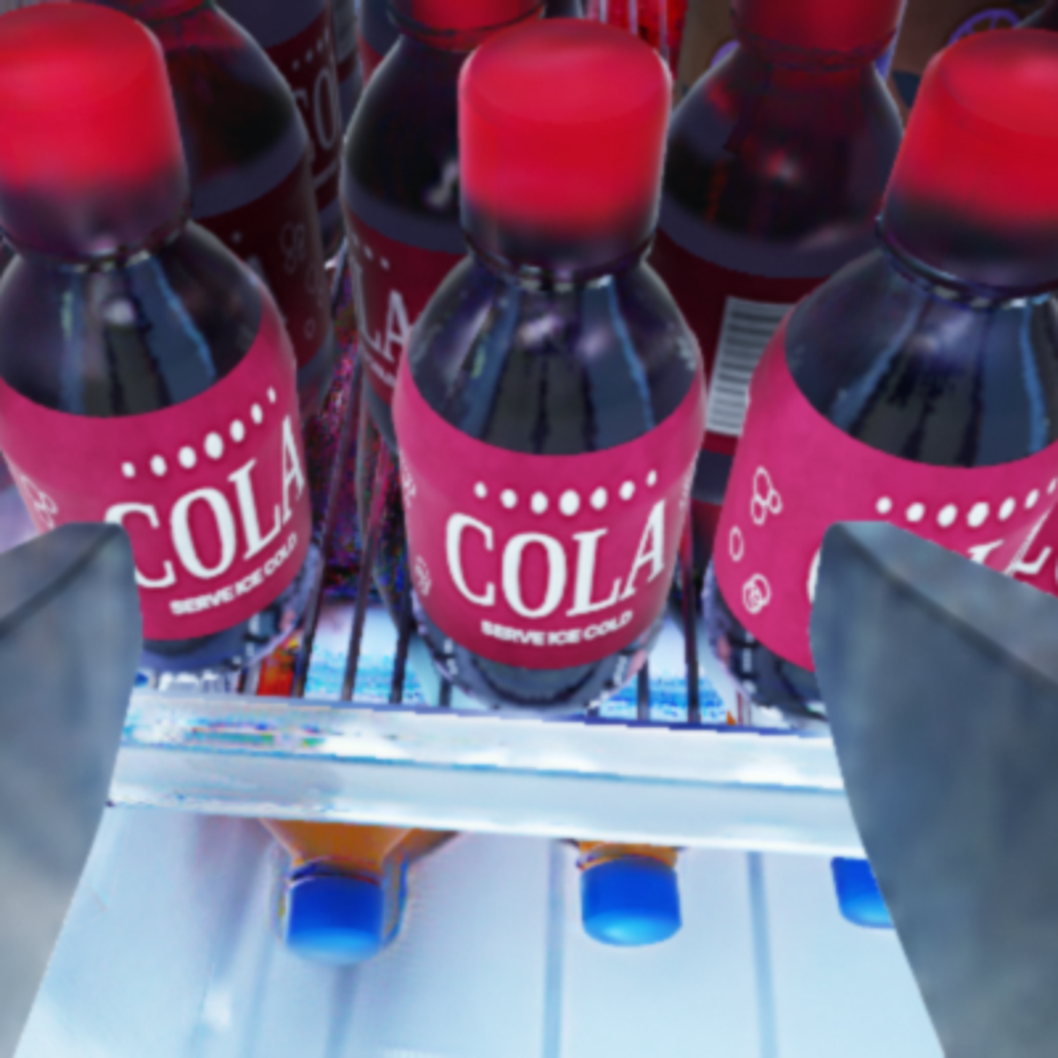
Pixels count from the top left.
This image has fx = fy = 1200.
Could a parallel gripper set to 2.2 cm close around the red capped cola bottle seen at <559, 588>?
No.
